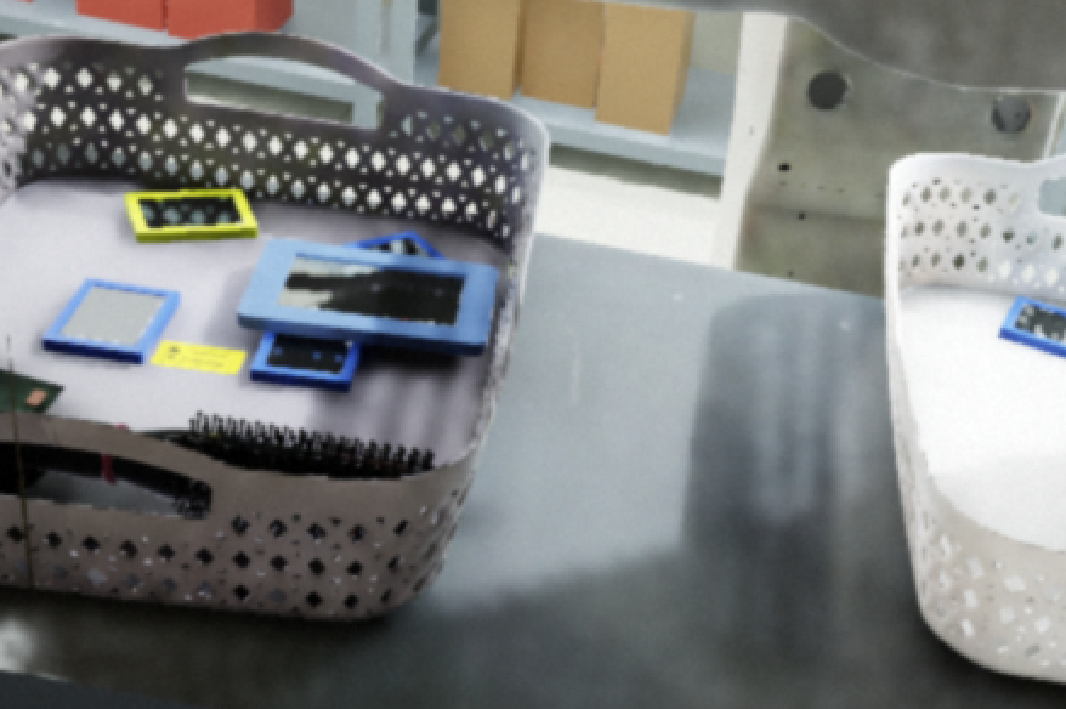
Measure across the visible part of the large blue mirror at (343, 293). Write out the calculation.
Real size ≈ 10.6 cm
Opposite edges: (247, 281), (492, 312)
Size in pixels = sqrt((492 - 247)^2 + (312 - 281)^2) = 247 px
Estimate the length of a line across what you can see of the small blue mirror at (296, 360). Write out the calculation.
Real size ≈ 4.2 cm
Opposite edges: (255, 355), (356, 368)
Size in pixels = sqrt((356 - 255)^2 + (368 - 355)^2) = 102 px
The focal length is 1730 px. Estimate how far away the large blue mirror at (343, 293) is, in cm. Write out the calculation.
Distance from the camera = focal length * real size / size in pixels = 1730 * 10.6 / 247 = 74.2 cm
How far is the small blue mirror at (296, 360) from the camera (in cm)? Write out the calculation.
Distance from the camera = focal length * real size / size in pixels = 1730 * 4.2 / 102 = 71.2 cm
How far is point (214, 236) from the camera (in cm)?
80.5
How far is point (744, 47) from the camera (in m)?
1.284
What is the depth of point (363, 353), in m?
0.747
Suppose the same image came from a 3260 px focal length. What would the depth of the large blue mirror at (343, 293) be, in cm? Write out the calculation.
Distance from the camera = focal length * real size / size in pixels = 3260 * 10.6 / 247 = 139.9 cm
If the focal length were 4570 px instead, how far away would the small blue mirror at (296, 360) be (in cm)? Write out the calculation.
Distance from the camera = focal length * real size / size in pixels = 4570 * 4.2 / 102 = 188.2 cm
